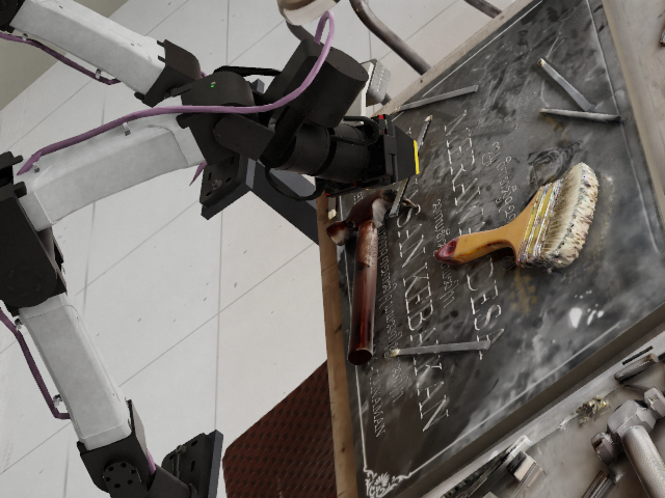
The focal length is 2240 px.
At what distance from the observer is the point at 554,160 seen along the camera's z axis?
2302 mm

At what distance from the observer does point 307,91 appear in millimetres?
2152

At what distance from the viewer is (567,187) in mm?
2211

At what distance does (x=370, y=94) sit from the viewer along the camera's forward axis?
7.419 feet

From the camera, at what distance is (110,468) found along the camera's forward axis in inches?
91.71

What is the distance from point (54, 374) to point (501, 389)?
46.4 centimetres

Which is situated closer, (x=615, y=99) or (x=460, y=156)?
(x=615, y=99)

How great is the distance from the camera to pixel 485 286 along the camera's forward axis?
225.6 cm

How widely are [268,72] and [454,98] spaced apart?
0.383 meters

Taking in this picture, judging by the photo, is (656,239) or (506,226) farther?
(506,226)

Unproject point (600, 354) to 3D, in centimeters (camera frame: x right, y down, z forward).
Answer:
(24.6, 9.7, 206.3)

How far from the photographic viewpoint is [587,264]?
7.064 feet

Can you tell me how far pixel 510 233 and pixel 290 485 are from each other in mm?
601

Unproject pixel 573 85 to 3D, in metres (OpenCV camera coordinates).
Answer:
(0.253, -0.172, 2.361)

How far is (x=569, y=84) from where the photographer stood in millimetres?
2360

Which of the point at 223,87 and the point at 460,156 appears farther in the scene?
the point at 460,156

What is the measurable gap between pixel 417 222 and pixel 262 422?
1.707 ft
